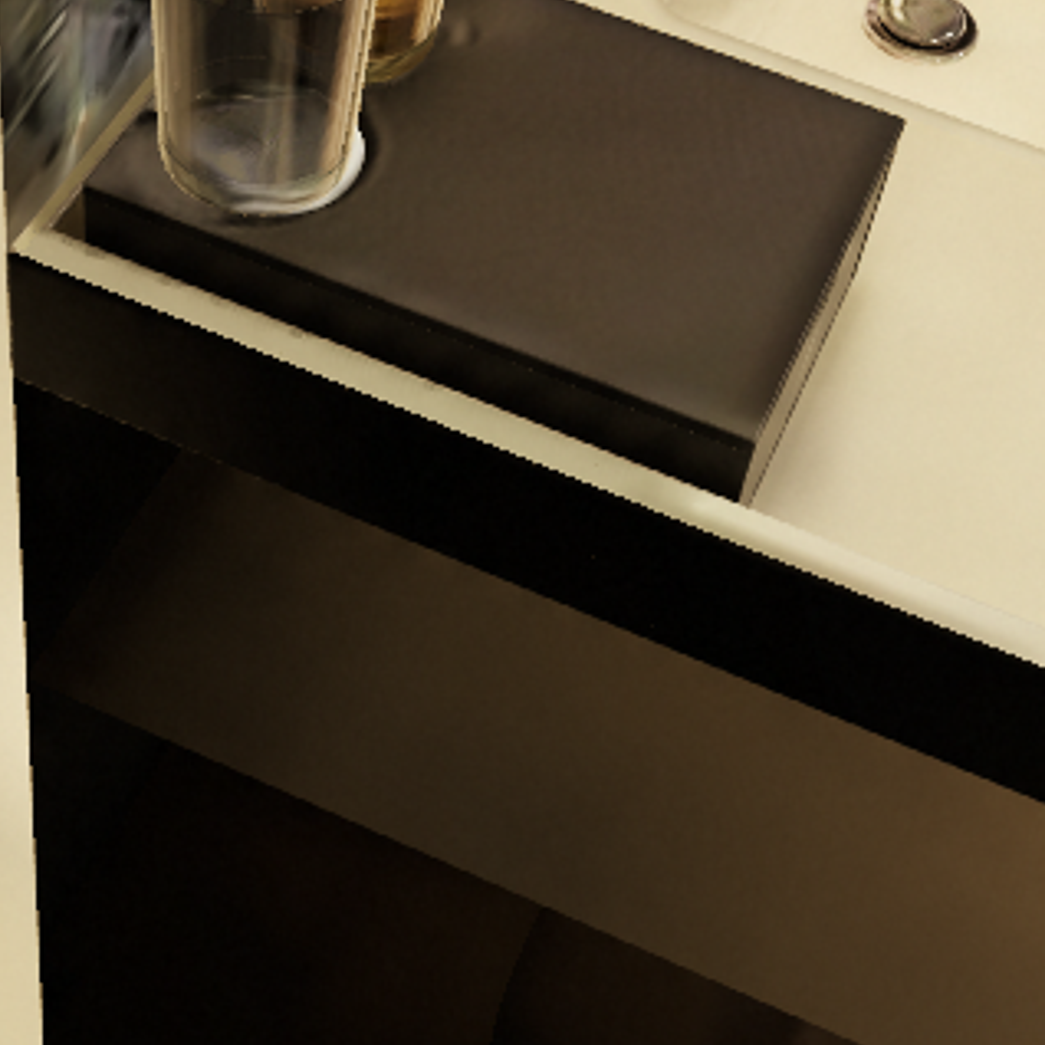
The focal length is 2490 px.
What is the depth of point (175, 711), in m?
1.071
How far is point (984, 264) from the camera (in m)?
1.012
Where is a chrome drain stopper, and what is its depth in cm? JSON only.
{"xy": [905, 14], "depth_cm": 136.2}
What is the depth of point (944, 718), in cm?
83.6
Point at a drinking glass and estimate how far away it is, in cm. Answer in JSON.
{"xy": [261, 106], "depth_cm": 81.9}
